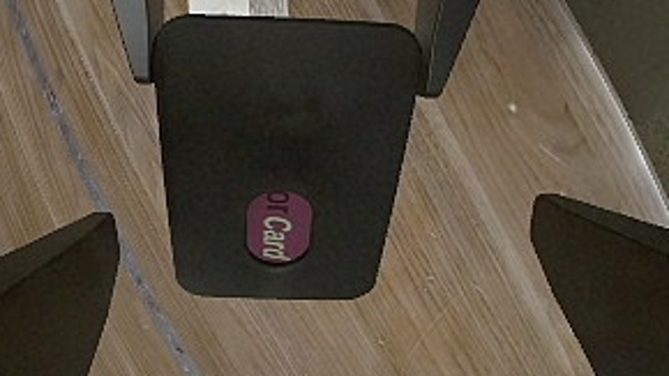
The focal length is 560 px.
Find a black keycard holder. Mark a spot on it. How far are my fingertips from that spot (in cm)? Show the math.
Where the fingertips would meet: pixel (329, 233), depth ~ 10.9 cm
Black keycard holder: pixel (236, 132), depth ~ 14.0 cm
Ahead = object depth - fingertip depth = 14.0 - 10.9 = 3.1 cm
Right of the fingertips ~ -2.2 cm
Down from the fingertips ~ -1.9 cm
Total distance = sqrt(ahead**2 + right**2 + down**2) = sqrt(3.1**2 + (-2.2)**2 + (-1.9)**2) = 4.2 cm
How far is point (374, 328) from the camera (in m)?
0.41
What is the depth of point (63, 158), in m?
0.58
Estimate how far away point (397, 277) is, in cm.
39.9
